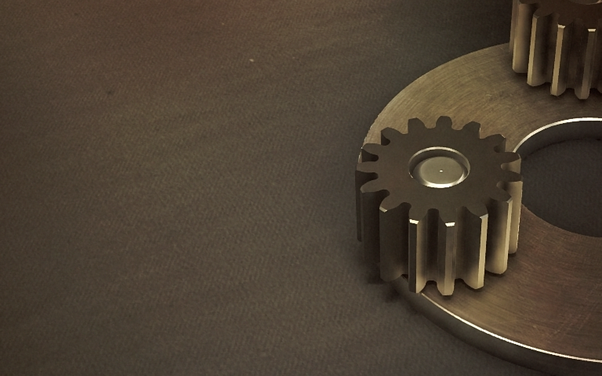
How far does the camera sit from the gear seen at (444, 229)? 28.7 cm
How far is pixel (539, 173) from me, looking through this camera? 34.9 cm
Let me know the depth of pixel (323, 45). 40.4 cm
Could you tell me how far apart pixel (169, 113) and the gear seen at (444, 229) really are? 12.5 cm
pixel (420, 180) further than 15 cm from cam
Answer yes or no. yes
What's the spatial distance between pixel (420, 180) and pixel (561, 26)? 7.8 cm
Give me the range from the camera to pixel (278, 121). 37.5 cm
